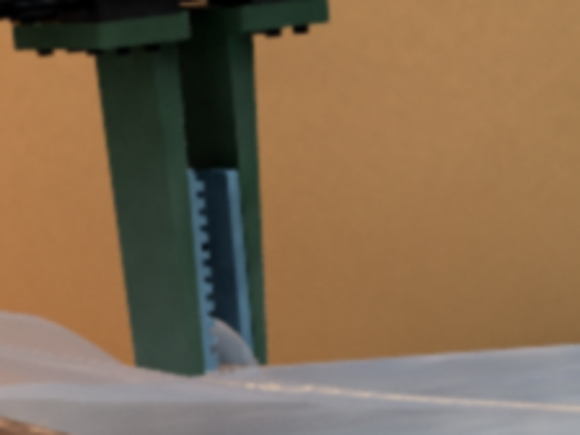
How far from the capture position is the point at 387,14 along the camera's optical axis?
217.5 centimetres

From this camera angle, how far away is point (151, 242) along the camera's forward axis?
1.103 metres

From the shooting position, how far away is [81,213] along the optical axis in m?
2.213

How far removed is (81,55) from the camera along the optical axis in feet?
7.231

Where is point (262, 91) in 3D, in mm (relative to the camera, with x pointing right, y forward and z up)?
(-13, 2190, 58)

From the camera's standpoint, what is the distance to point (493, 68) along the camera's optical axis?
2.169 metres

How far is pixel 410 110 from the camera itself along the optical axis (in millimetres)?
2178

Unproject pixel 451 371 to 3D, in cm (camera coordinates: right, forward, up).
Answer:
(4.1, 120.1, -3.9)

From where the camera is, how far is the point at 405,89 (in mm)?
2178

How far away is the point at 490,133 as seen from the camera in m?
2.173

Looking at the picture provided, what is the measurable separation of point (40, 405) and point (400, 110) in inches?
38.56

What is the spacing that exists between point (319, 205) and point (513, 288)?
0.322 ft

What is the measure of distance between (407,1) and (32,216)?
8.12 inches

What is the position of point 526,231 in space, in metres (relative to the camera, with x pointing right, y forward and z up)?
(0.109, 2.175, -0.007)

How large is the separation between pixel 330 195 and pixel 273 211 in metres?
0.028

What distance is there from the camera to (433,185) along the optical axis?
2180mm
